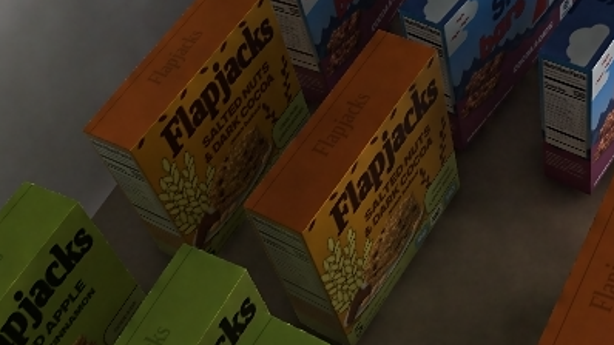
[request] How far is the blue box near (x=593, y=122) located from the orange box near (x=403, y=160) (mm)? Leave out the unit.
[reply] 127
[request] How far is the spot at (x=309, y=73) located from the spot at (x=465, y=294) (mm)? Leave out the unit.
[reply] 217
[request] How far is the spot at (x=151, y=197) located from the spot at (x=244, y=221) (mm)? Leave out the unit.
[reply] 109
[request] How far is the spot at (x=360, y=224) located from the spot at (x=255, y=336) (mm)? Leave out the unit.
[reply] 119
